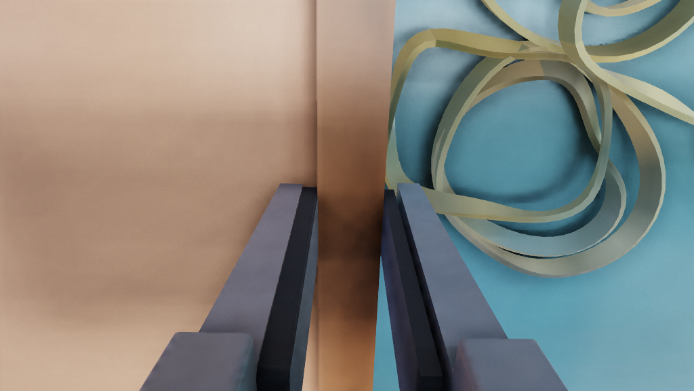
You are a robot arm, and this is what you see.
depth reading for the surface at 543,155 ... 14.8 centimetres
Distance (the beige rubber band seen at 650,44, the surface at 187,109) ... 13.3 centimetres
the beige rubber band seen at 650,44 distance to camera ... 12.8 centimetres
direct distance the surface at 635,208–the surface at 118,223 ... 15.5 centimetres
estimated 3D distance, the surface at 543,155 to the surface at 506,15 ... 5.1 centimetres
